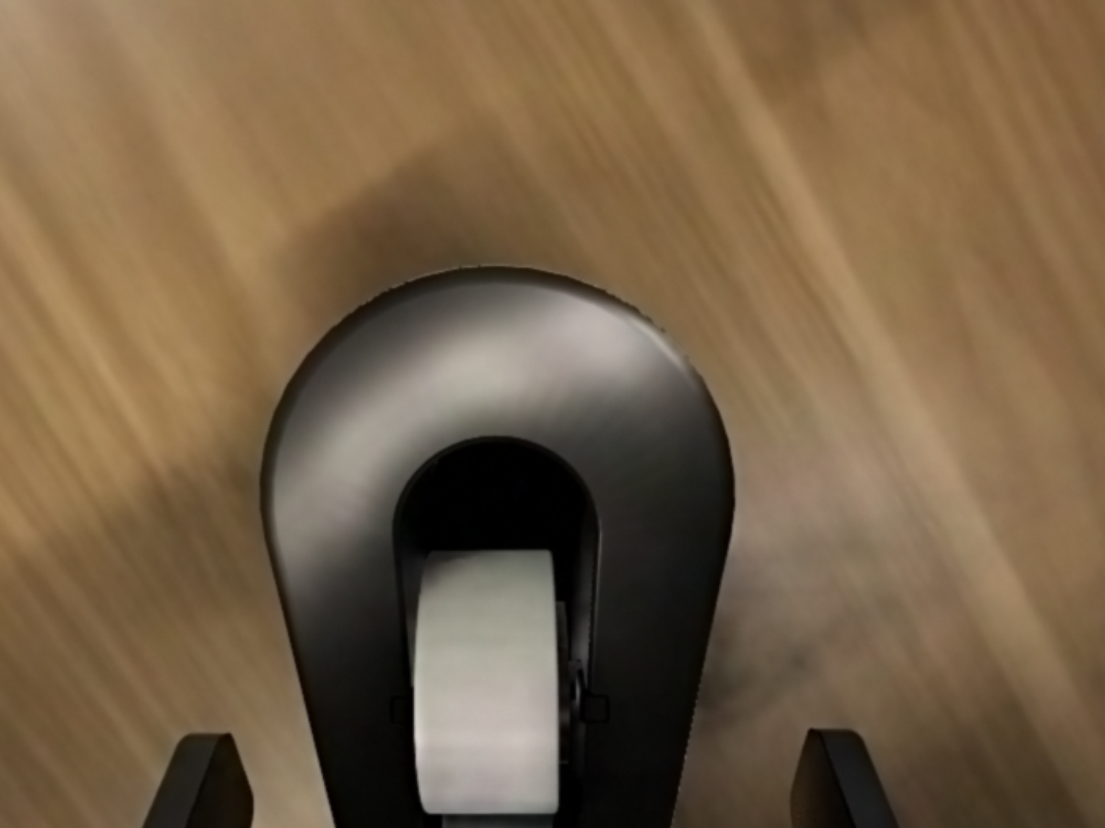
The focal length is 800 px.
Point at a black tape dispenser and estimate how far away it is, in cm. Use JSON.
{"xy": [471, 732], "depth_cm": 10.8}
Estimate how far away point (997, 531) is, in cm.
17.2
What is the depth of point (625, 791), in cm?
12.3
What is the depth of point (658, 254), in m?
0.162
